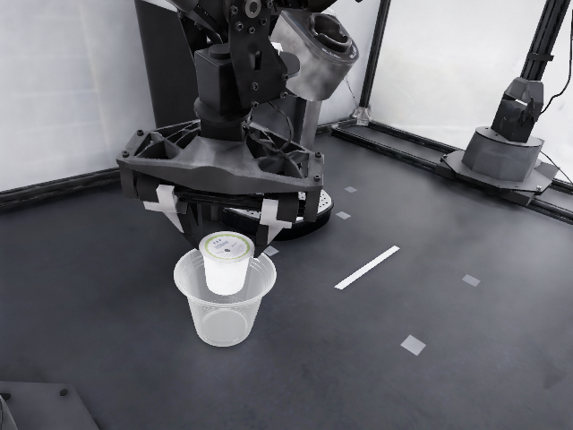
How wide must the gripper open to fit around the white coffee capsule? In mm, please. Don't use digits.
thirty-nine millimetres
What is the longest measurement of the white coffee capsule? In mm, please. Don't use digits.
sixty millimetres
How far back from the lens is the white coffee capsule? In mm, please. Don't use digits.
three hundred fifty-four millimetres
